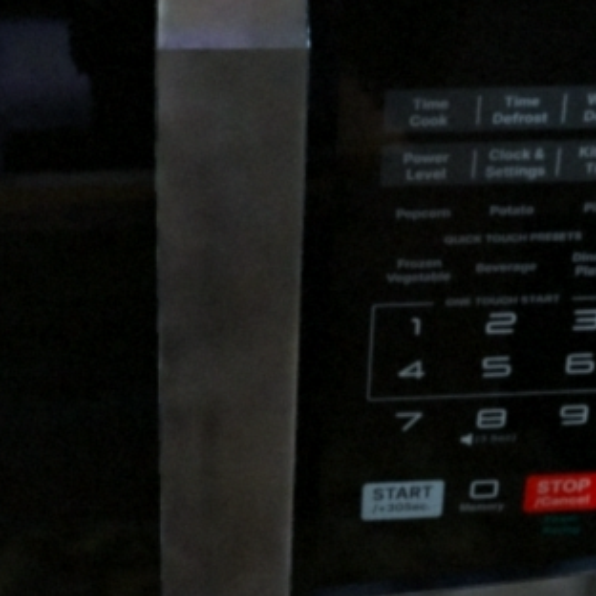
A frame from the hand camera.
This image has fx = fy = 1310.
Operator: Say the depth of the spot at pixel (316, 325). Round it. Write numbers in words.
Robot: twenty-six centimetres
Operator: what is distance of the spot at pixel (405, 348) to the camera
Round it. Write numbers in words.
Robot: thirty centimetres
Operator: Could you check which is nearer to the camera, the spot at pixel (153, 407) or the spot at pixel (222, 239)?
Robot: the spot at pixel (222, 239)
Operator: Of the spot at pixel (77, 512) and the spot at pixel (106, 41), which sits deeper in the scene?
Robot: the spot at pixel (77, 512)
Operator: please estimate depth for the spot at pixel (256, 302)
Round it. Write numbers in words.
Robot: twenty-two centimetres
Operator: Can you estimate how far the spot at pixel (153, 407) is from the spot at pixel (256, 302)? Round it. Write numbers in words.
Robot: six centimetres
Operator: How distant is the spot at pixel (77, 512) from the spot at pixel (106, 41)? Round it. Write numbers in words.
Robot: ten centimetres
